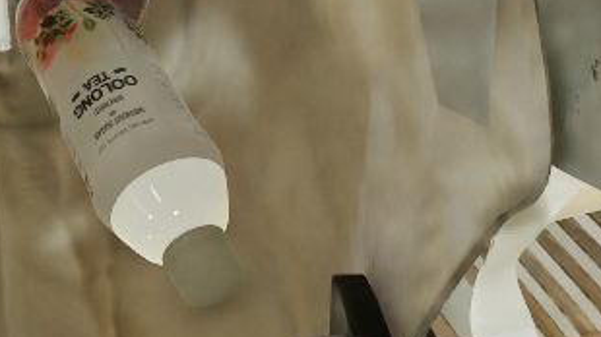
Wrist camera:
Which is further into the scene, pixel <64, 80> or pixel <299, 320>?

Pixel <64, 80>, I'd say.

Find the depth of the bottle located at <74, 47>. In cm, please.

Maybe 36.4 cm.

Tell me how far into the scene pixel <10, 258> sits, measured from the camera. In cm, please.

Estimated at 33.2 cm.

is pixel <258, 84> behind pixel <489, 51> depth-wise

Yes

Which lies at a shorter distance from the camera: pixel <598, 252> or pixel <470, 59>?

Pixel <470, 59>, I think.

